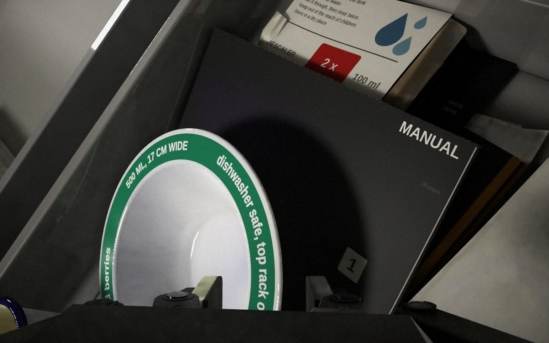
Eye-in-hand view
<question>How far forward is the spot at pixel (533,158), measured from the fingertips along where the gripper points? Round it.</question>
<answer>approx. 3 inches</answer>
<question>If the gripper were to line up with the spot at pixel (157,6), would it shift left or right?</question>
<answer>left</answer>
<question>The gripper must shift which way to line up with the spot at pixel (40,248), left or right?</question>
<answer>left</answer>
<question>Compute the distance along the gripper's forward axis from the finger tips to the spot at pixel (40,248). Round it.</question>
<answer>approx. 7 inches</answer>
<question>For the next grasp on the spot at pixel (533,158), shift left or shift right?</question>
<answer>right</answer>
